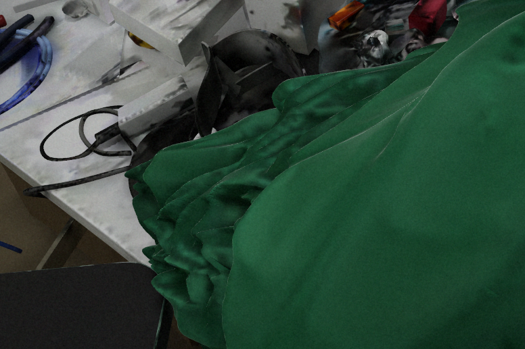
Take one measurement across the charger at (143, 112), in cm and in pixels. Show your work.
Real size ≈ 9.1 cm
Edges: (118, 126), (188, 88)
Size in pixels = √((188 - 118)² + (126 - 88)²) = 80 px
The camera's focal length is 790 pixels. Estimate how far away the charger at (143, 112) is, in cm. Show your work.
Depth = focal length × real size / size in pixels = 790 × 9.1 / 80 = 89.9 cm
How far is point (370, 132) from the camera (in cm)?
56.9
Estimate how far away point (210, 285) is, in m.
0.62
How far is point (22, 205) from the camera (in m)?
1.93
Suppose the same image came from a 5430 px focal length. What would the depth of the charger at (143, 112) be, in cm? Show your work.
Depth = focal length × real size / size in pixels = 5430 × 9.1 / 80 = 617.7 cm
